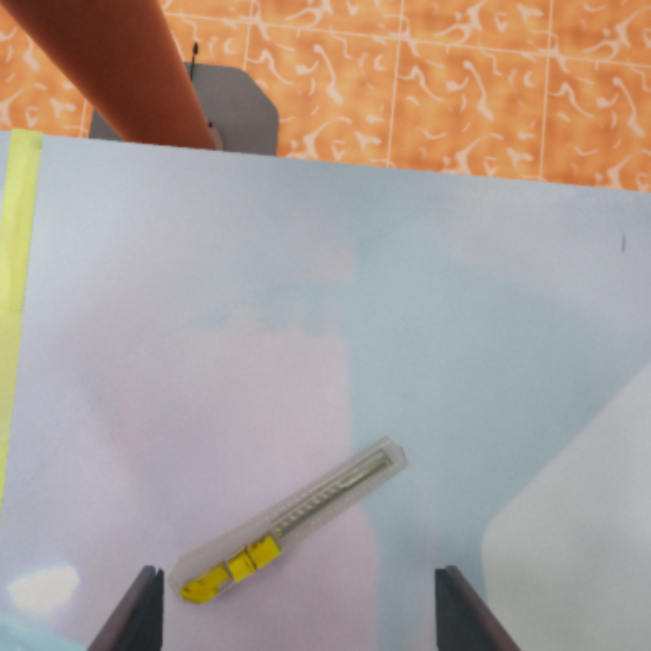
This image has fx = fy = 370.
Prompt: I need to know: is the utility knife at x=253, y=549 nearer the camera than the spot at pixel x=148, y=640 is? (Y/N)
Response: N

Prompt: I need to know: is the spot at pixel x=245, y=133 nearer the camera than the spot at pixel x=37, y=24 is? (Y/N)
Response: N

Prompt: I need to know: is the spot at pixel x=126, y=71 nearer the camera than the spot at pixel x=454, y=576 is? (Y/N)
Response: N

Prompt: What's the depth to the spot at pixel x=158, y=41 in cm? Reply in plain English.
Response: The distance from the camera to the spot at pixel x=158, y=41 is 46.5 centimetres.

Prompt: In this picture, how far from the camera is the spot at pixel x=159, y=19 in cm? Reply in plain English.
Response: The spot at pixel x=159, y=19 appears at a camera distance of 45.6 centimetres.

